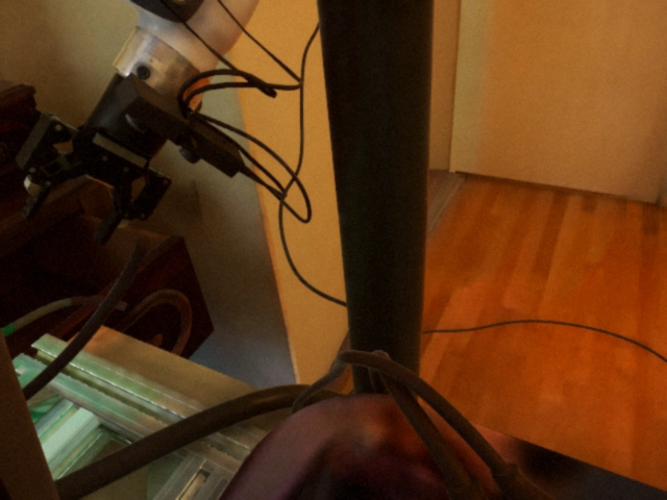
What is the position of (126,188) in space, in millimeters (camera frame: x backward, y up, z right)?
(-510, 67, -224)

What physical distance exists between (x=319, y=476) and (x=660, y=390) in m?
1.502

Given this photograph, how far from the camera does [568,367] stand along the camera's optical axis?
4.510 feet

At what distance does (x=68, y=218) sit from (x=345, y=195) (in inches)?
26.78

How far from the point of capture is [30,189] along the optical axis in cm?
45.6

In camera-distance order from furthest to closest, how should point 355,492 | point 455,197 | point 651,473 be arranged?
point 455,197
point 651,473
point 355,492

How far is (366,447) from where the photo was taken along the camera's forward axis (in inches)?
5.38

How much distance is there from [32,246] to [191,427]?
0.712 metres

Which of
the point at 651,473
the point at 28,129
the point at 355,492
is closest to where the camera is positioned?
the point at 355,492

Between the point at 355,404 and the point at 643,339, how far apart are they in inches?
63.25

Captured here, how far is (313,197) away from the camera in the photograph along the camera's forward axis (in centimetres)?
109.6

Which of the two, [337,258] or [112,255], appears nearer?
[112,255]

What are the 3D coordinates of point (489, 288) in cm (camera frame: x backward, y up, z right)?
(-166.6, -13.5, 55.2)

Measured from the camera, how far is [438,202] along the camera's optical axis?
2.136m

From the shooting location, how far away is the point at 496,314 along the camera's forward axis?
156.4 cm

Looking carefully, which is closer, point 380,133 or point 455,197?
point 380,133

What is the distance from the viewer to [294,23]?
34.72 inches

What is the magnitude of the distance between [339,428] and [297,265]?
3.071 ft

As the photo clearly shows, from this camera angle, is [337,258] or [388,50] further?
[337,258]

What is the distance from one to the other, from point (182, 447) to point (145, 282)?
0.322 meters

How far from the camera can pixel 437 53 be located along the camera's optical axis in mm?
2047

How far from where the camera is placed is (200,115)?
1.437 feet

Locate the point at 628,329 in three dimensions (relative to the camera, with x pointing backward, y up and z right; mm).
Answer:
(-1466, -249, 922)
